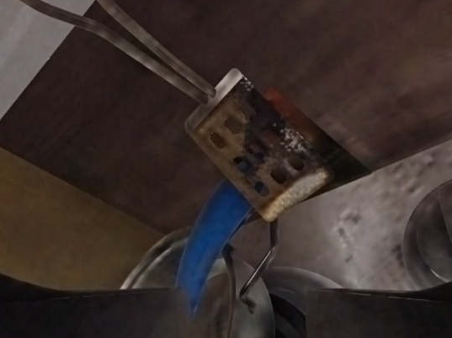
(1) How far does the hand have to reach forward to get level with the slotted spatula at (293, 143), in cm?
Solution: ~1.8 centimetres
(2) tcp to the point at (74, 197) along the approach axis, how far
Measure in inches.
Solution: ~4.4 inches
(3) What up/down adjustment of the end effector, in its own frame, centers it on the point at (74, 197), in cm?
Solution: down by 3.1 centimetres
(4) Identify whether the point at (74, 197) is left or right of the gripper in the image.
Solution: left
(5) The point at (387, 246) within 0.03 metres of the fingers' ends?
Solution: no
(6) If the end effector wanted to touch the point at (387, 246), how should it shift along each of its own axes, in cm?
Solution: right by 5.6 centimetres, down by 1.8 centimetres, forward by 4.9 centimetres
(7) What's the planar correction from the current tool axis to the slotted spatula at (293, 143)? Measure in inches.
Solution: right by 0.5 inches, up by 1.5 inches
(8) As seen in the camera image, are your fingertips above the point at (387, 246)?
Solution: no
